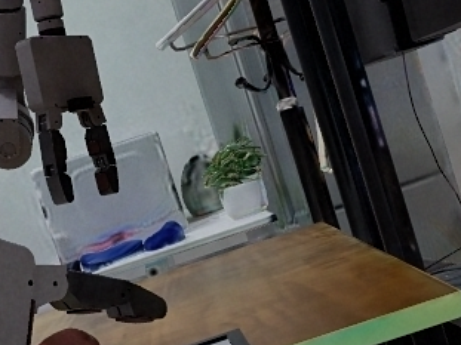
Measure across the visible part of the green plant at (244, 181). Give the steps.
Physical span: about 19.0 cm
Endpoints: (218, 149), (266, 208)
Apparent span = sqrt((266 - 218)^2 + (208 - 149)^2) = 76 px
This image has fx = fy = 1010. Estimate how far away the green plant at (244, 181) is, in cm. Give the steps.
Depth = focal length * physical span / apparent span = 1010 * 19.0 / 76 = 252.5 cm
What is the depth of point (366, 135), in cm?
143.5
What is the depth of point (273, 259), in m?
1.667
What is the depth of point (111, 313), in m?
0.929
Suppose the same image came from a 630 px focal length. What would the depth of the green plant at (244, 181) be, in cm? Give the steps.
Depth = focal length * physical span / apparent span = 630 * 19.0 / 76 = 157.5 cm
